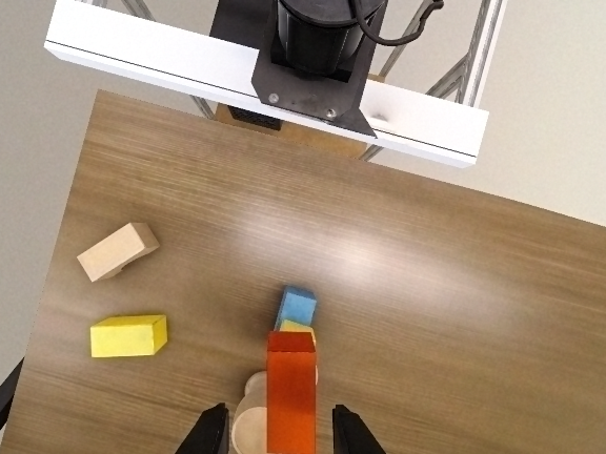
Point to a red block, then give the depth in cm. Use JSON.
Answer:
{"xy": [291, 391], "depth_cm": 15.0}

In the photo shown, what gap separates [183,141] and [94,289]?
0.185 meters

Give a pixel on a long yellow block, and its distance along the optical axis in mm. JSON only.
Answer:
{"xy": [103, 338], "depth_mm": 227}

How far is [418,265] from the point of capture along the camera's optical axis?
10.98 inches

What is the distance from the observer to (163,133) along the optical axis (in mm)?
259

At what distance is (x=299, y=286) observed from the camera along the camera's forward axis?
0.269 m

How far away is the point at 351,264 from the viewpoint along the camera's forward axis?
274 mm

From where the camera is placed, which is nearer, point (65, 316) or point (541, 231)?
point (65, 316)

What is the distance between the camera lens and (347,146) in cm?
83.2

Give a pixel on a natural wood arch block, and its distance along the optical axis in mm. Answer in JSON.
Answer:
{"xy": [130, 248], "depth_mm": 229}

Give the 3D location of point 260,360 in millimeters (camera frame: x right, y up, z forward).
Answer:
(-46, -142, 266)

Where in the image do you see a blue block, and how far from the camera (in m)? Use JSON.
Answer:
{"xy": [304, 305], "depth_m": 0.240}

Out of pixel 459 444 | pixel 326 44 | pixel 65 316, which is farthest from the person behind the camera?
pixel 459 444

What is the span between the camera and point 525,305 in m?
0.287

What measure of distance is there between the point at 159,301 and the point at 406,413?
286mm

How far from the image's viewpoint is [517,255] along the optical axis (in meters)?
0.287

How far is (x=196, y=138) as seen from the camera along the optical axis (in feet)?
0.860

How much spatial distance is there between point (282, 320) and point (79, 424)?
0.251m

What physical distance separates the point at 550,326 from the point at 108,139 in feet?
1.660

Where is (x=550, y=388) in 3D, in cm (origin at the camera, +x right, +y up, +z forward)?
(25.6, -16.8, 28.8)

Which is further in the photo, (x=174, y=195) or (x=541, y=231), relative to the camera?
(x=541, y=231)
